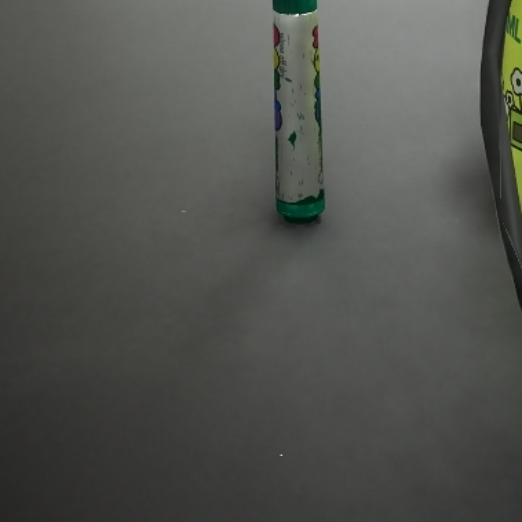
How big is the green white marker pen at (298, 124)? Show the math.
Physical size ~ 8.5 cm
Edge pixels: (297, 15), (300, 224)
Size in the image = sqrt((300 - 297)**2 + (224 - 15)**2) = 209 px
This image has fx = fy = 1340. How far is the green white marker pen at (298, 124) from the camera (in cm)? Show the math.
Depth = focal length * physical size / size in the image = 1340 * 8.5 / 209 = 54.5 cm
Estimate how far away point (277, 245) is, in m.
0.52
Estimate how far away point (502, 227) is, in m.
0.26
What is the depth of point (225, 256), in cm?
51.3
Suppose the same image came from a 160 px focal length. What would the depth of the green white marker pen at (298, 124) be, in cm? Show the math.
Depth = focal length * physical size / size in the image = 160 * 8.5 / 209 = 6.5 cm
